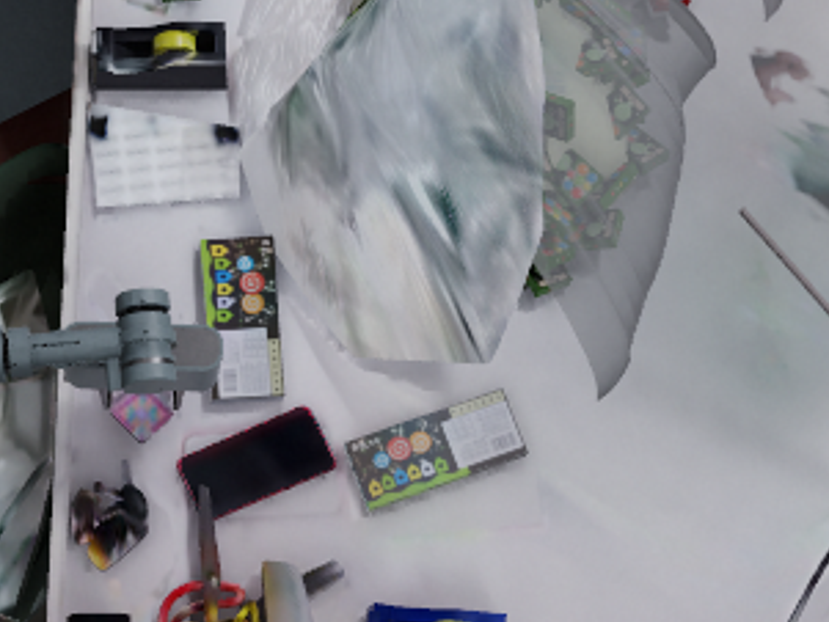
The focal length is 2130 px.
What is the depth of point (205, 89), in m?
2.483
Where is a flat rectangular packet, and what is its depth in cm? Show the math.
Position in the image: (384, 458)
Endpoints: (355, 477), (514, 421)
Span in the image = √((514 - 355)² + (477 - 421)²) = 169 px
Real span ≈ 19.0 cm
Depth = focal length × real span / span in the image = 2130 × 19.0 / 169 = 239.5 cm
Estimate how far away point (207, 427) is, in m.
2.347
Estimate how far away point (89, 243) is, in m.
2.390
